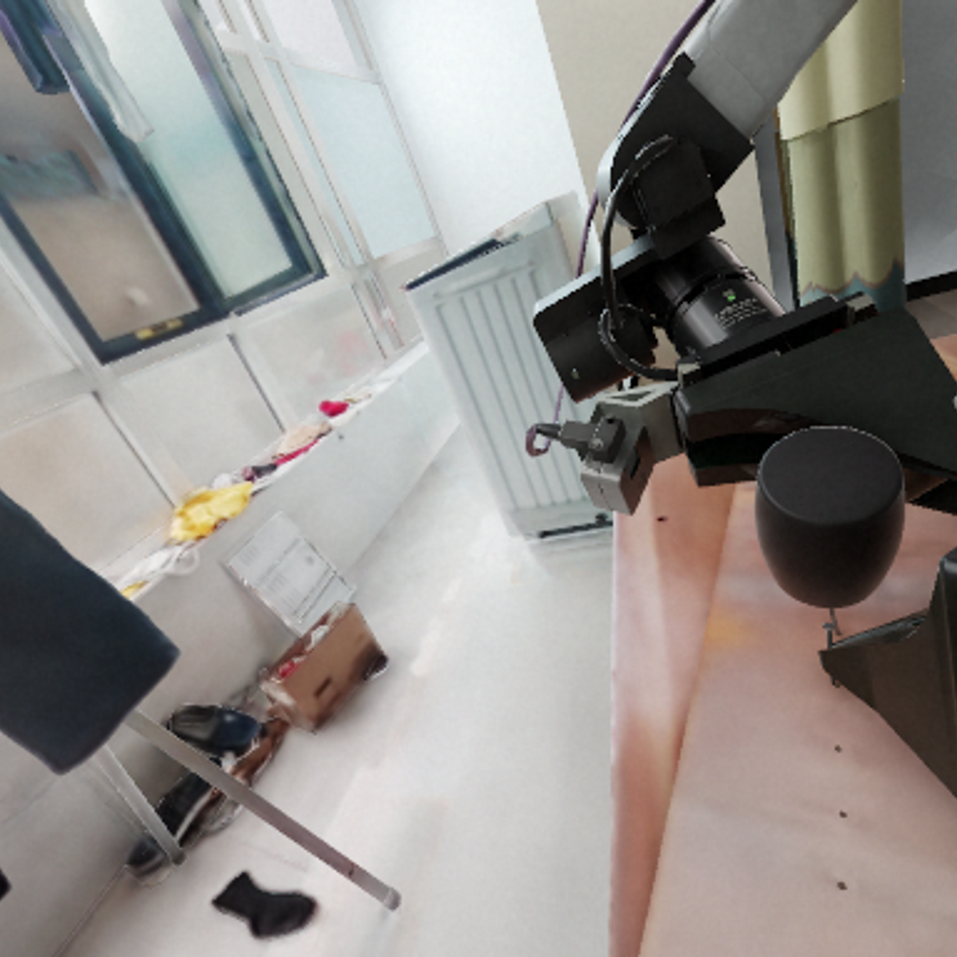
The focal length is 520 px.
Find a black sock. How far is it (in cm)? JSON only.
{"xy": [250, 900], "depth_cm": 103.2}
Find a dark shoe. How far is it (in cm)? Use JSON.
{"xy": [200, 726], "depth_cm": 134.5}
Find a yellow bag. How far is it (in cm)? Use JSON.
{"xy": [195, 507], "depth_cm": 171.3}
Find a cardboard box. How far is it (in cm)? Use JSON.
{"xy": [297, 679], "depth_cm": 135.6}
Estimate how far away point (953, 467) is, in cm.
20.6
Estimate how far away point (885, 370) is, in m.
0.222
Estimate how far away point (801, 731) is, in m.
0.236
